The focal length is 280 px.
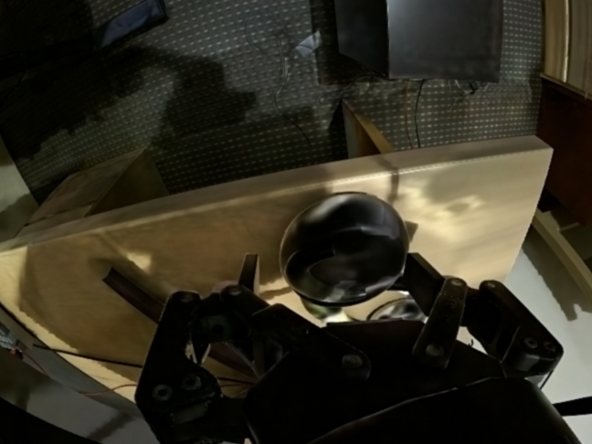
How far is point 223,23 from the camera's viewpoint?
672mm

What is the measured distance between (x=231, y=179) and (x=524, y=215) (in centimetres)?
94.8

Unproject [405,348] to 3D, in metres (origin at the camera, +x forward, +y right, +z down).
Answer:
(0.081, 0.035, 0.041)

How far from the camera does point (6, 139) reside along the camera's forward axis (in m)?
0.785

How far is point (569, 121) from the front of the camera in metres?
0.680

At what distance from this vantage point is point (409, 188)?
165 millimetres

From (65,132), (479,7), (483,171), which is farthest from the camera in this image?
(65,132)

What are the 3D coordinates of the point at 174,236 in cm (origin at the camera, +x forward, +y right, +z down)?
(18.2, -8.3, 1.0)

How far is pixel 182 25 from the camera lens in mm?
660

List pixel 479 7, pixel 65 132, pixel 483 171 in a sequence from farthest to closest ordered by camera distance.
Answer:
pixel 65 132 > pixel 479 7 > pixel 483 171

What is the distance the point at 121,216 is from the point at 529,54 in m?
1.307

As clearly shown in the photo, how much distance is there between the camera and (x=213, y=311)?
0.343 ft

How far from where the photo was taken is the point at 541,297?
84.4 cm

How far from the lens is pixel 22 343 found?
278 mm

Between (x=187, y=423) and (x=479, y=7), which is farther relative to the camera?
(x=479, y=7)

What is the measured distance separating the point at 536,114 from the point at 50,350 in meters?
1.695

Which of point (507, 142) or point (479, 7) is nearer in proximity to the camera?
point (507, 142)

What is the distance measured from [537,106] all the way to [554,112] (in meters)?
0.086

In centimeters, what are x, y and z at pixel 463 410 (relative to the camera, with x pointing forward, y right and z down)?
(3.2, 2.6, 3.0)

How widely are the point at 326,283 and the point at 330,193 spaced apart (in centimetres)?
5.6

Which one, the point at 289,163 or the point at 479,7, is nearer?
the point at 479,7

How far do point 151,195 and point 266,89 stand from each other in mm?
533

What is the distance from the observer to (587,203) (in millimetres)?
666
